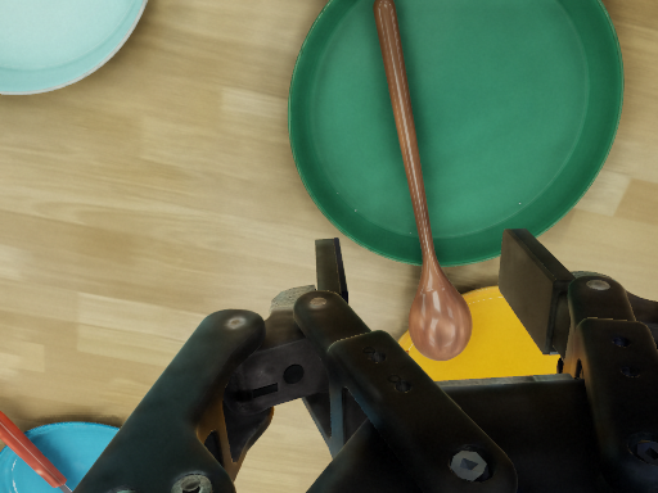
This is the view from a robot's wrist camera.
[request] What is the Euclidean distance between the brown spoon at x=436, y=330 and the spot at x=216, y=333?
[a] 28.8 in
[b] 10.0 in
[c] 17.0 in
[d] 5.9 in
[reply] [b] 10.0 in
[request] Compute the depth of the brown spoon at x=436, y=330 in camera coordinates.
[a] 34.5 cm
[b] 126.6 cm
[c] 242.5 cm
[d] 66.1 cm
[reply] [a] 34.5 cm
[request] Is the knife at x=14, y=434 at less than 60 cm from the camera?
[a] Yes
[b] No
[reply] [a] Yes
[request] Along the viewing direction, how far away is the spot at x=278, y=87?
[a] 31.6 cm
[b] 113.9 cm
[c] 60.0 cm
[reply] [a] 31.6 cm
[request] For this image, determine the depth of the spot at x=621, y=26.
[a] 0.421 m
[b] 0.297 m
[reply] [b] 0.297 m
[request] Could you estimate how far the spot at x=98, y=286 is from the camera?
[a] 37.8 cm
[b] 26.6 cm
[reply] [a] 37.8 cm
